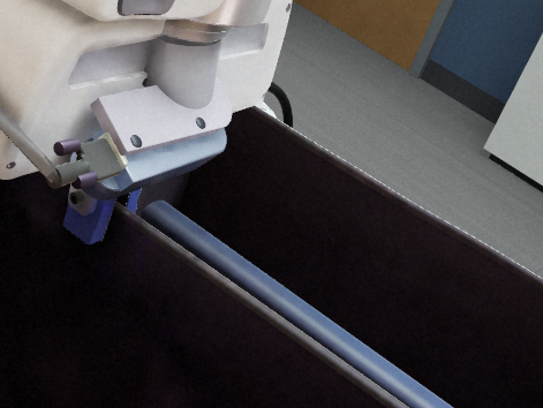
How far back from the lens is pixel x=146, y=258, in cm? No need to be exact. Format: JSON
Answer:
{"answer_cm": 45}
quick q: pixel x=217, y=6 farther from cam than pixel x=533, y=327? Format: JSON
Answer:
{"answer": false}
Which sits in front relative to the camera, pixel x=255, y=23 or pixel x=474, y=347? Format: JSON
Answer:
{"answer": "pixel x=255, y=23"}
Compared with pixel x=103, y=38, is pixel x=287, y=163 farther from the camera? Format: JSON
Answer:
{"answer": true}
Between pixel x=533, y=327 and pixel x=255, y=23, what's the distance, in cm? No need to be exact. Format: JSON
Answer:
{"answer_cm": 27}
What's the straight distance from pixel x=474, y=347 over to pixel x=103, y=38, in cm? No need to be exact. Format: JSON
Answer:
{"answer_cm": 33}
